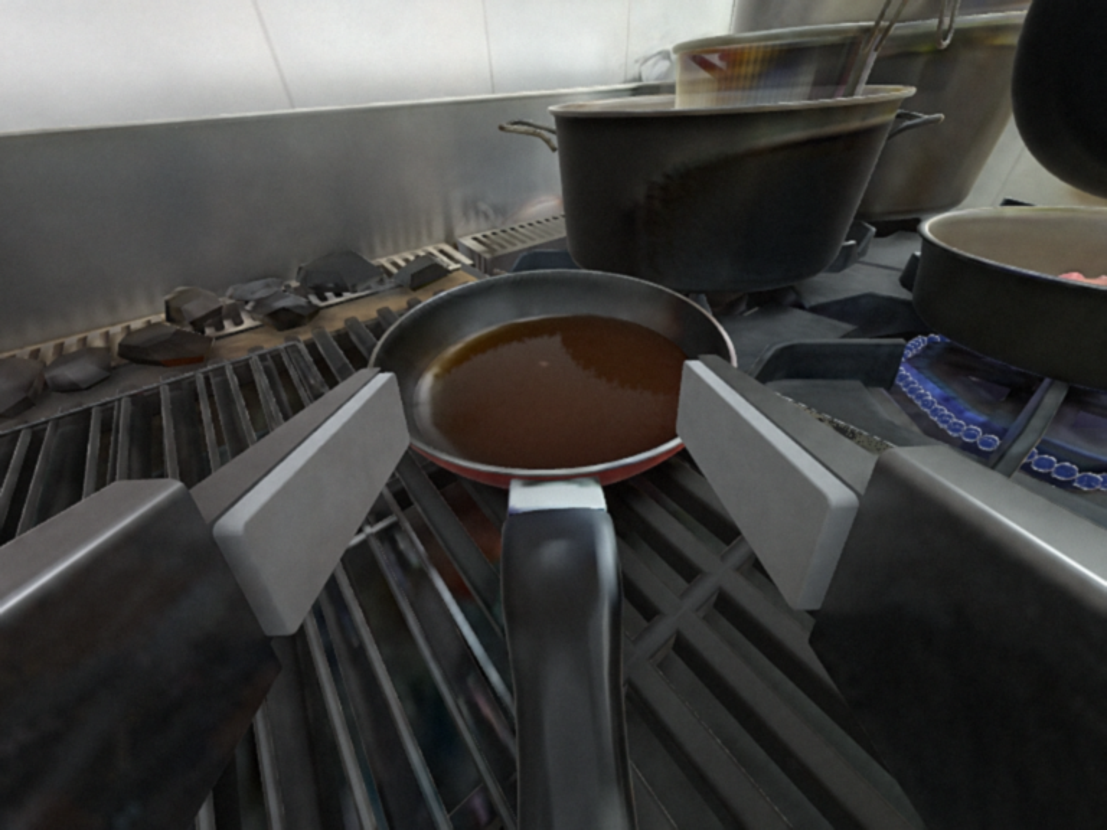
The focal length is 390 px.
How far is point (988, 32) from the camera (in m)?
0.349
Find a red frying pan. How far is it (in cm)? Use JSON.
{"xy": [518, 417], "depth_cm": 19.9}
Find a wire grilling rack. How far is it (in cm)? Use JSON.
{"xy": [88, 474], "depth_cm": 18.3}
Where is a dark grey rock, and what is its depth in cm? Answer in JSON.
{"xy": [312, 275], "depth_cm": 38.9}
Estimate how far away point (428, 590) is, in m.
0.150
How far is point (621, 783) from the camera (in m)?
0.068
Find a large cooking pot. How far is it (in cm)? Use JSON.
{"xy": [717, 198], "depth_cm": 27.2}
